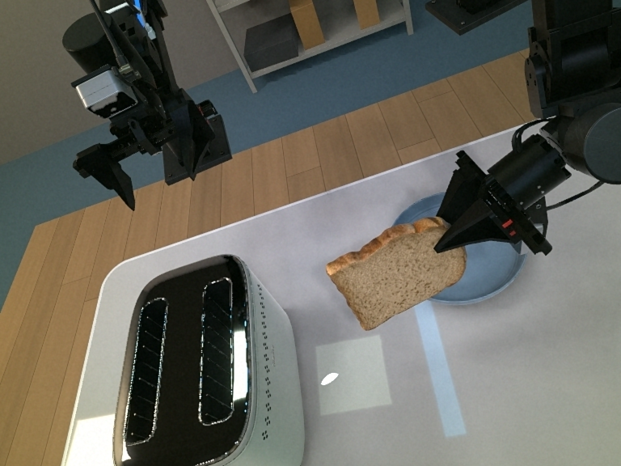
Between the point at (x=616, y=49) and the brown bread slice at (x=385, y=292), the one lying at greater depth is the brown bread slice at (x=385, y=292).
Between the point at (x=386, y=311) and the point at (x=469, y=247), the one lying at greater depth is the point at (x=469, y=247).
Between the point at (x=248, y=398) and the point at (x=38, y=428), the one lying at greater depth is the point at (x=38, y=428).
